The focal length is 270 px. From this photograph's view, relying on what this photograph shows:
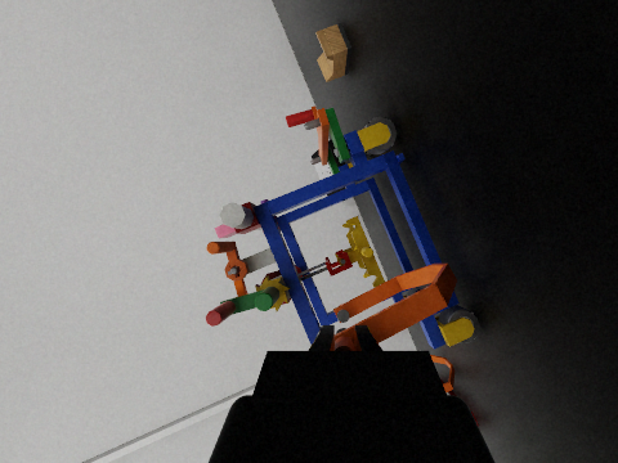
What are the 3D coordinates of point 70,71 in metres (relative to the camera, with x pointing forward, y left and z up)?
(0.841, 0.653, 0.449)

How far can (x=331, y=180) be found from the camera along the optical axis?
0.31m

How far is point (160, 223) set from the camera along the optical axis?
838 mm

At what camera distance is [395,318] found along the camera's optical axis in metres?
0.14

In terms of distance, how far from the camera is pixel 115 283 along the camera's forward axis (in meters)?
0.85

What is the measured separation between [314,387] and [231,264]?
25.3 cm

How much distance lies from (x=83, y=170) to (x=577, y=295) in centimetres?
107.8

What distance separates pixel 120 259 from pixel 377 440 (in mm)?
961

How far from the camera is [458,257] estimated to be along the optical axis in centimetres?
28.0

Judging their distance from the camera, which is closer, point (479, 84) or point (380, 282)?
point (479, 84)

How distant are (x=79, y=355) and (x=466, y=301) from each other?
1044 millimetres

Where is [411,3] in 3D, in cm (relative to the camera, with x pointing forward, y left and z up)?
(19.4, -8.0, 17.4)

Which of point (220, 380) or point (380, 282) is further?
point (220, 380)

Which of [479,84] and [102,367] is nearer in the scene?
[479,84]

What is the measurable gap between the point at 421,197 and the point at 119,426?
1067 millimetres

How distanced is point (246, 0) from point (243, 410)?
41.15 inches

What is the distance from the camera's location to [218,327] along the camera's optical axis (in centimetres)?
83.7

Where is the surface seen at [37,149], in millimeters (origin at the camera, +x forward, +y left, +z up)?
(851, 741, 228)

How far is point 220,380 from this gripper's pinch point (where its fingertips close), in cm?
84.9

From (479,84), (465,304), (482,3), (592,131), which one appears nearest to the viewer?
(592,131)

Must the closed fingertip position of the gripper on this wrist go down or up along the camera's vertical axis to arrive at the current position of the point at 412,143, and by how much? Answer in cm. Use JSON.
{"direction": "up", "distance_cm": 15.4}

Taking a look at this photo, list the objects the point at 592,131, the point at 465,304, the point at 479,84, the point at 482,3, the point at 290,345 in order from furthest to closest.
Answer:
the point at 290,345 → the point at 465,304 → the point at 479,84 → the point at 482,3 → the point at 592,131

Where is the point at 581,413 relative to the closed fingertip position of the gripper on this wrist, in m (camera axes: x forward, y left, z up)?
(0.045, -0.192, -0.085)

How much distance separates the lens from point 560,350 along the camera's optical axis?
0.581 ft

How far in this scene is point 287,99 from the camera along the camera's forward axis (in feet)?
2.66

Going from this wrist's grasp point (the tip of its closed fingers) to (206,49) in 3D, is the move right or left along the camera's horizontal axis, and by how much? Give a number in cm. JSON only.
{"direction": "left", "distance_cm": 30.3}

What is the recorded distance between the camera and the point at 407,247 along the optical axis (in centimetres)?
46.0
